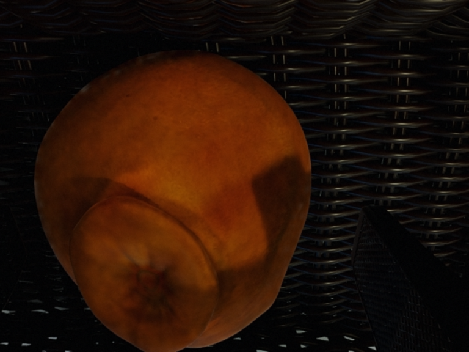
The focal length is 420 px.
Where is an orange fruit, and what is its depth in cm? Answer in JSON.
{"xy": [207, 211], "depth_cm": 9.5}
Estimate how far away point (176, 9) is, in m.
0.106
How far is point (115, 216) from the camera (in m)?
0.083
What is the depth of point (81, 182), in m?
0.095
